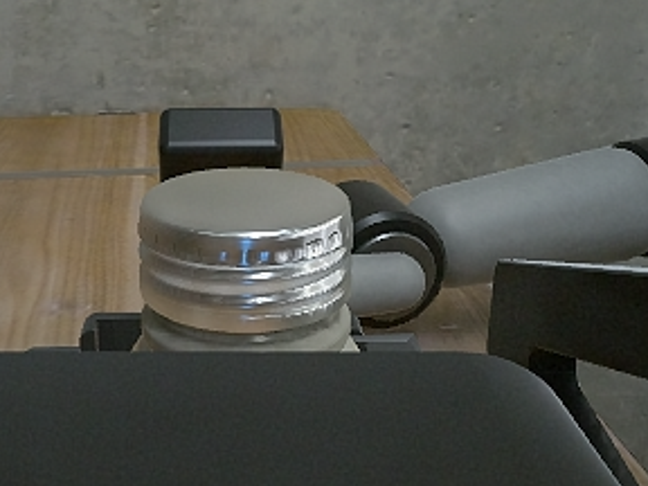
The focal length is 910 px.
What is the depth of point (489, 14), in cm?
101.0
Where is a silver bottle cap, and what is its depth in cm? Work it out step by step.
Pixel: (264, 248)
Edge pixels: (137, 250), (350, 250)
Apparent size = 350 − 137 = 213 px
Actual size ≈ 3.7 cm
Depth = focal length × actual size ÷ apparent size = 910 × 3.7 ÷ 213 = 15.8 cm
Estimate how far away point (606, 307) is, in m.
0.090
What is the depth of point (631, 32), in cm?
102.3
